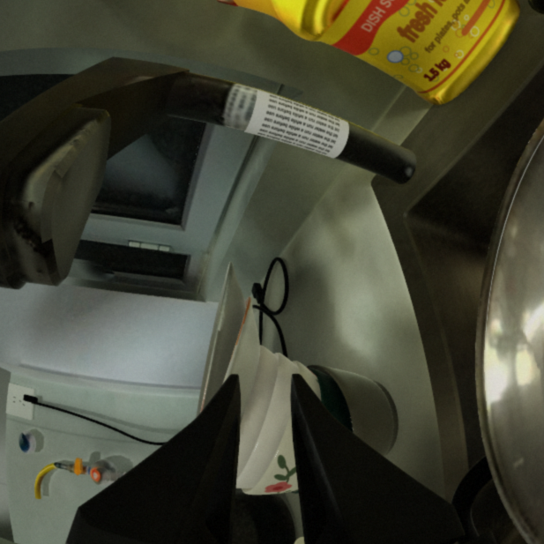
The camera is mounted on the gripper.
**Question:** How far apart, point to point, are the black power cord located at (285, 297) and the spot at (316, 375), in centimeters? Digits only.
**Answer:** 25.5

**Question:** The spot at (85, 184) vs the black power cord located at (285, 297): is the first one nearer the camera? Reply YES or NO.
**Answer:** YES.

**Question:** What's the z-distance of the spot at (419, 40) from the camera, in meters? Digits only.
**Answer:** 0.137

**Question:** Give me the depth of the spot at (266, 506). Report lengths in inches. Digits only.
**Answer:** 13.4

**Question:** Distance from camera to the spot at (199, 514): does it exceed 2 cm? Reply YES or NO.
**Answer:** YES.

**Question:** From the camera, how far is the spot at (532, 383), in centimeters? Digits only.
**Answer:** 15.1

